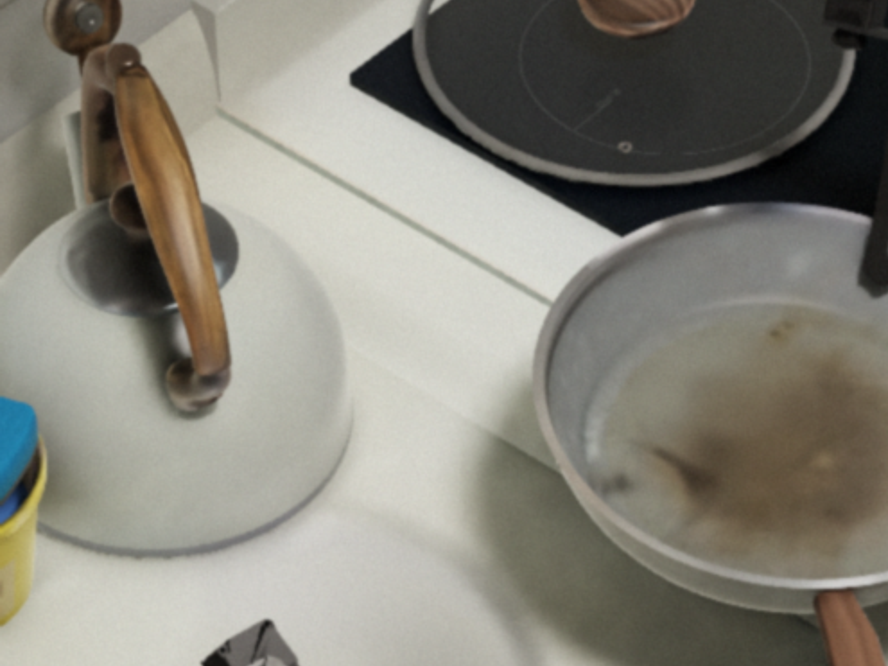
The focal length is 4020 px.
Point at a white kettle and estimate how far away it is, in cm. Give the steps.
Pixel: (122, 429)
Opposite edges: (9, 266), (310, 266)
Apparent span = 310 − 9 = 301 px
Physical span ≈ 15.1 cm
Depth = focal length × physical span / apparent span = 4020 × 15.1 / 301 = 201.7 cm
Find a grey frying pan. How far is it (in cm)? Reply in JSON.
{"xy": [826, 499], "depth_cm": 194.7}
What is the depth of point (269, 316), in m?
2.003
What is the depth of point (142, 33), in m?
2.168
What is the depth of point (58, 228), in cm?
203.0
